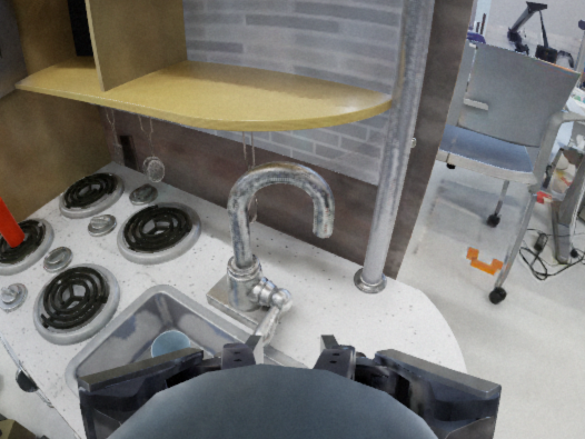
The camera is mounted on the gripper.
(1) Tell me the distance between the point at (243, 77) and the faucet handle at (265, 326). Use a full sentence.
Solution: Between the point at (243, 77) and the faucet handle at (265, 326), the distance is 25.2 centimetres.
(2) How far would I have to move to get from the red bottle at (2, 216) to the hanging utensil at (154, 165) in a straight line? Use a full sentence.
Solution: distance from the red bottle at (2, 216) to the hanging utensil at (154, 165) is roughly 26.3 centimetres
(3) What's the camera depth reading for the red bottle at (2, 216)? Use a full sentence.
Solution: The red bottle at (2, 216) sits 42.9 centimetres from the camera.
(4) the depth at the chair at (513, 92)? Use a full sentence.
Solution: The estimated depth of the chair at (513, 92) from the camera is 69.7 centimetres.
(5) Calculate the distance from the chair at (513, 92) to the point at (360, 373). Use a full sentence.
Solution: Taking depth into account, the chair at (513, 92) and the point at (360, 373) are 83.1 centimetres apart.
